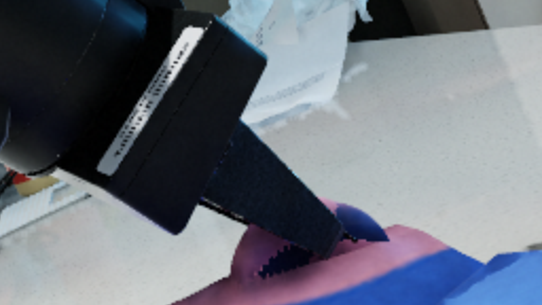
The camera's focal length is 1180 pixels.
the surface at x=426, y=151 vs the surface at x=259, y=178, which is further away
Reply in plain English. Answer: The surface at x=426, y=151 is deeper.
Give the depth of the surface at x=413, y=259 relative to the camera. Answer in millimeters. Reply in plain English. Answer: Looks like 359 mm.
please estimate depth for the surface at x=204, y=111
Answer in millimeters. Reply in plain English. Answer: I'd say 278 mm.
